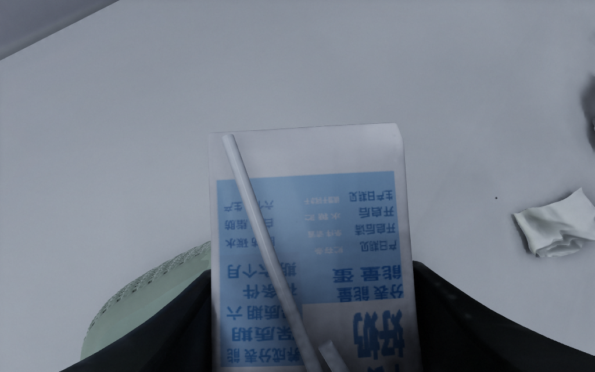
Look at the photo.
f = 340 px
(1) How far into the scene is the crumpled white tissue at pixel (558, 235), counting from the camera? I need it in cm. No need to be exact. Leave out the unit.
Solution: 29
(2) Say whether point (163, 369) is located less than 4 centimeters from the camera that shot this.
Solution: no
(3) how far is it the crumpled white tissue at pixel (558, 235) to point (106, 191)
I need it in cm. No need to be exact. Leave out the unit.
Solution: 40
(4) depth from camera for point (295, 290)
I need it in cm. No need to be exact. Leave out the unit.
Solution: 10
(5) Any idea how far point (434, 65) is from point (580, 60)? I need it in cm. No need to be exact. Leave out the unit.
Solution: 14
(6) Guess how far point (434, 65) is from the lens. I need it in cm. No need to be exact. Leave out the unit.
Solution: 32
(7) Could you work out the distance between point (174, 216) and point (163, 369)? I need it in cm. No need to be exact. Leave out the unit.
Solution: 25
